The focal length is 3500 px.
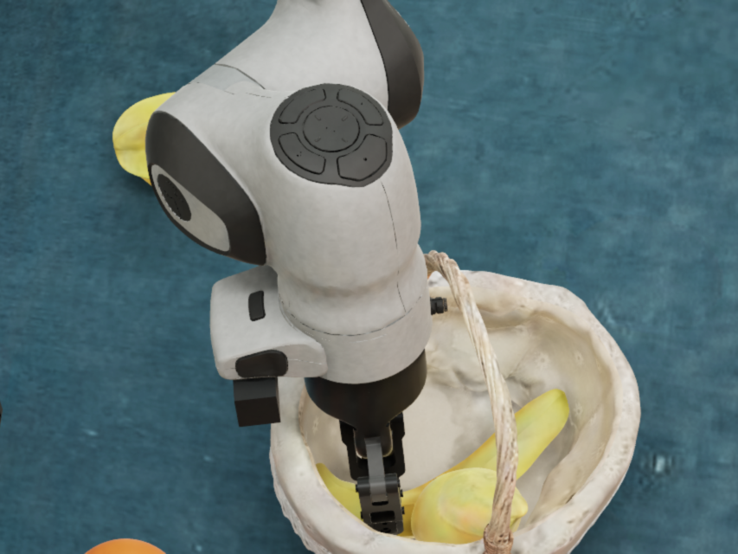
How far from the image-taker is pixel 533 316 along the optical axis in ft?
7.33

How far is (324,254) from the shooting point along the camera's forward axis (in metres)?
1.98

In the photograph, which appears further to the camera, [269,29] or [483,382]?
[483,382]

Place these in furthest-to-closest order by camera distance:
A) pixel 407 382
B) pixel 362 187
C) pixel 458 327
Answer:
pixel 458 327
pixel 407 382
pixel 362 187

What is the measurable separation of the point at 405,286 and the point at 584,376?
10.06 inches

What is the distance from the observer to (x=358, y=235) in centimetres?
196.7

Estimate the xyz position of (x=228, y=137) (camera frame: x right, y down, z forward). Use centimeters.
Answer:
(-8.0, -8.0, 199.8)

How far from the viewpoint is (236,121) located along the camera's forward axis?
2.00 m

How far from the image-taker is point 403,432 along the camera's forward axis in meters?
2.14

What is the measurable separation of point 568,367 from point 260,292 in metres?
0.27

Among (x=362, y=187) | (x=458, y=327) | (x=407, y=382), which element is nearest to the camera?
(x=362, y=187)

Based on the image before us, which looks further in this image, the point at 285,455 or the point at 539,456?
the point at 539,456

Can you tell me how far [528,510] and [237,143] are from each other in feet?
1.32

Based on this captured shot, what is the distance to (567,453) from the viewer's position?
227.1 cm

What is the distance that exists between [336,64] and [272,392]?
0.647ft

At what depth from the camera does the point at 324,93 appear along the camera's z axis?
197.5 cm

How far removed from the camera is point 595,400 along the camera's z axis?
2227 mm

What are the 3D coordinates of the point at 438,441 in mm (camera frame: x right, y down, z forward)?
(45, 107, 2289)

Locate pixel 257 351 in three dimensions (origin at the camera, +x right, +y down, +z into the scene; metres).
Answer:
(-0.065, 0.044, 2.054)

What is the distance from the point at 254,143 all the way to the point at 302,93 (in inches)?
1.54

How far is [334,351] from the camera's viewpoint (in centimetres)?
204.4

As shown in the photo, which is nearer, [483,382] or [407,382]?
[407,382]

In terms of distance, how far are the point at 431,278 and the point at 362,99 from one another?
0.27 meters
